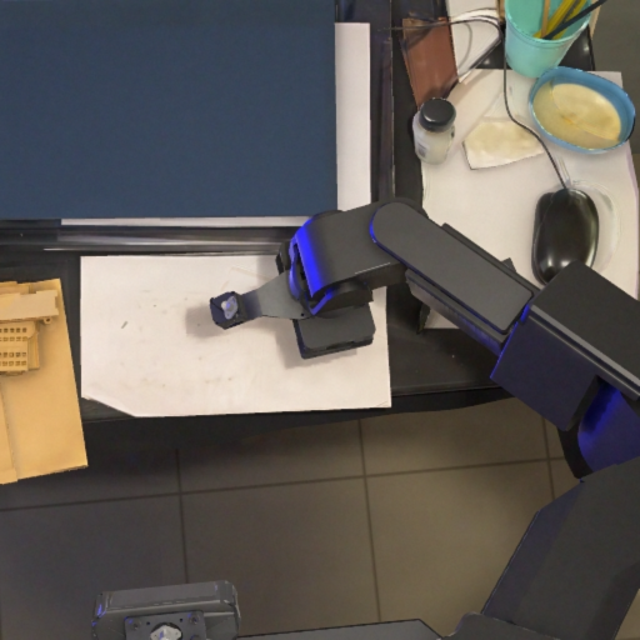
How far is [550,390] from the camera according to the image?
4.940ft

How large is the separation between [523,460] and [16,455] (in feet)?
3.285

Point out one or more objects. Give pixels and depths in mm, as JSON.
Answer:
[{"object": "blue bowl", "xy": [575, 94], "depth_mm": 1885}, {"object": "flat cream-white fragment", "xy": [509, 139], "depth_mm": 1875}]

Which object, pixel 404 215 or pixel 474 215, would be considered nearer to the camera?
pixel 404 215

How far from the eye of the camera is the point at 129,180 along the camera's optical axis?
1.804 meters

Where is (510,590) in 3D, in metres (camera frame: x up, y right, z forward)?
(-0.192, 0.135, 1.323)

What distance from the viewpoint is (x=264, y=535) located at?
8.456ft

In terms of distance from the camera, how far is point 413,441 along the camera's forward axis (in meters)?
2.614

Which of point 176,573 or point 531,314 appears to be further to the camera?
point 176,573

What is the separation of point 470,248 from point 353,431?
1.109m

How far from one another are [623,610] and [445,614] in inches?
48.18

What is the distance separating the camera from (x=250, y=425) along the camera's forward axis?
1.887m

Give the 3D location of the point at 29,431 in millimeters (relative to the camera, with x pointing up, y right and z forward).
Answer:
(-108, -280, 1797)

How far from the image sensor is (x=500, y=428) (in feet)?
8.596

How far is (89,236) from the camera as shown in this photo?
1.831 metres

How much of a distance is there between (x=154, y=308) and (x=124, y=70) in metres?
0.237

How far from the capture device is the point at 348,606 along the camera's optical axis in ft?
8.378

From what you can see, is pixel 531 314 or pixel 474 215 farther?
pixel 474 215
